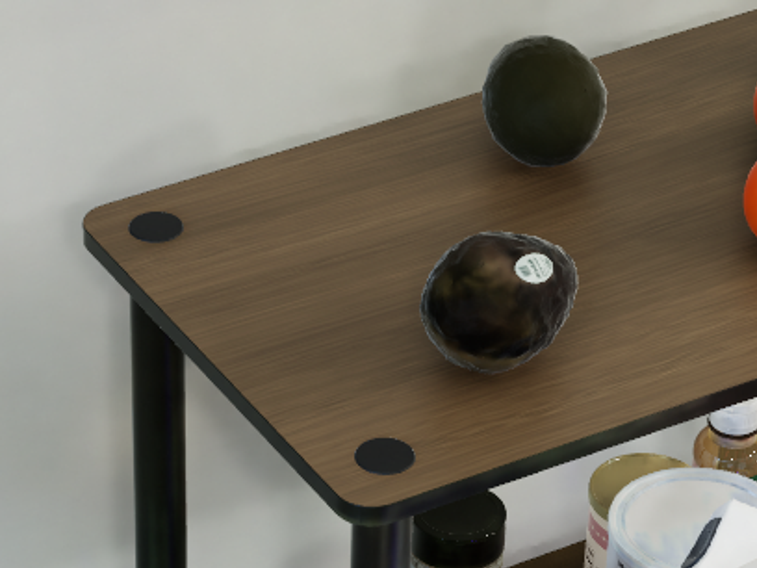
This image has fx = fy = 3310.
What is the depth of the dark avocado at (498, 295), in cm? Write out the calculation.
Real size ≈ 7.0 cm
Endpoints: (469, 369), (523, 233)
Size in pixels = sqrt((523 - 469)^2 + (369 - 233)^2) = 146 px
Depth = focal length * real size / size in pixels = 3310 * 7.0 / 146 = 158.7 cm
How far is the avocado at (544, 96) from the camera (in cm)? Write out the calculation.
Real size ≈ 6.9 cm
Endpoints: (544, 35), (544, 166)
Size in pixels = 166 - 35 = 131 px
Depth = focal length * real size / size in pixels = 3310 * 6.9 / 131 = 174.3 cm
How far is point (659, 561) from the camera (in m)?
1.828
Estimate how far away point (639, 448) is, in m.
2.202
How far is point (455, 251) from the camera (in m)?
1.586
